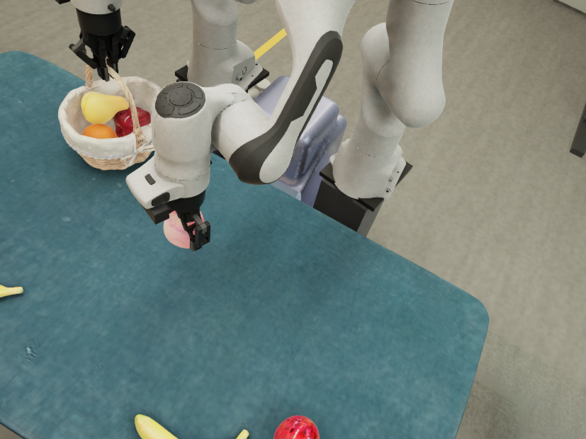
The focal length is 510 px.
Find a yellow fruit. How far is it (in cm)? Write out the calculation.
Pixel: (97, 107)
Endpoints: (101, 123), (106, 95)
Span in the image = √((106 - 101)² + (123 - 95)²) = 28 px
Real span ≈ 6.3 cm
Depth = focal length × real span / span in the image = 510 × 6.3 / 28 = 114.8 cm
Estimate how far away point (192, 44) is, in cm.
134.1
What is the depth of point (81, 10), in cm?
89.8
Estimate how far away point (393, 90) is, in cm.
97.6
